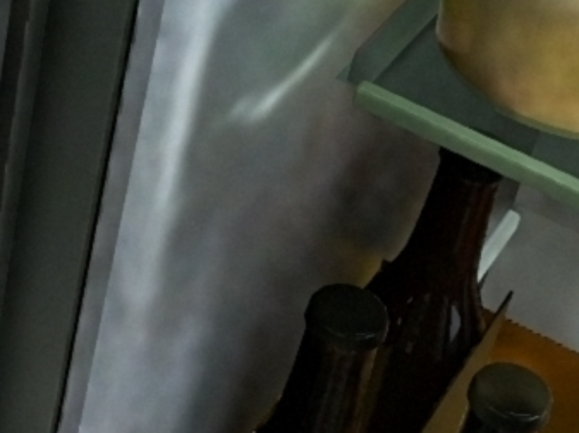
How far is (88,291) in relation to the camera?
514 mm

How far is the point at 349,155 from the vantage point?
66.8 cm

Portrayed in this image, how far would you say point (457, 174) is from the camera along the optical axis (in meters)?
0.721

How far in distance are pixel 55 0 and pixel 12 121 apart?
3.2 cm

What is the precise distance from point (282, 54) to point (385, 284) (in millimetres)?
246

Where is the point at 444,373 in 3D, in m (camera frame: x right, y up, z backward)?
(0.063, -0.064, -0.766)

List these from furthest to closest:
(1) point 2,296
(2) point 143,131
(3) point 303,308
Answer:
(3) point 303,308 > (1) point 2,296 > (2) point 143,131

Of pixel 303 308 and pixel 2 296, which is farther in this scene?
pixel 303 308

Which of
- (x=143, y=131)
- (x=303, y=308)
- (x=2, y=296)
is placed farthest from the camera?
(x=303, y=308)

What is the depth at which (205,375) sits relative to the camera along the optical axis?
2.025ft

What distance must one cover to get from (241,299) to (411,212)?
22.6 centimetres

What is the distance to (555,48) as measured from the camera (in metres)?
0.575

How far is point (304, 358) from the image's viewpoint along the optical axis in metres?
0.640

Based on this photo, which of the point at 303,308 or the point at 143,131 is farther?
the point at 303,308

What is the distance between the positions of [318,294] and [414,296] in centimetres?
12.6

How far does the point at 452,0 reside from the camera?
1.975ft

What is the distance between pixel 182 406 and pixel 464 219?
0.171 m

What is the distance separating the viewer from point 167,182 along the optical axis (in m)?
0.506

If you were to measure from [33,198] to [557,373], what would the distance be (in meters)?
0.359

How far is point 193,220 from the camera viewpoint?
537mm

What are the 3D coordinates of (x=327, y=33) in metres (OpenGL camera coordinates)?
(0.011, 0.055, -0.569)

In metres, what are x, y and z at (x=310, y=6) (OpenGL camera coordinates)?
(0.006, 0.060, -0.539)
